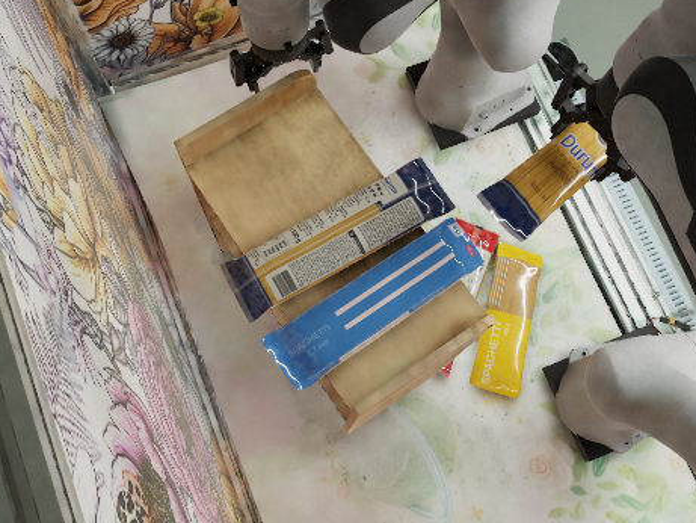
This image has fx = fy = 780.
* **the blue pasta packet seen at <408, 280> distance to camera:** 93 cm
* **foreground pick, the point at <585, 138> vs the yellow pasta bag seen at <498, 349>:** The point at <585, 138>
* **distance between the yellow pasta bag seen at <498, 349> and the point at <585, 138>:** 53 cm
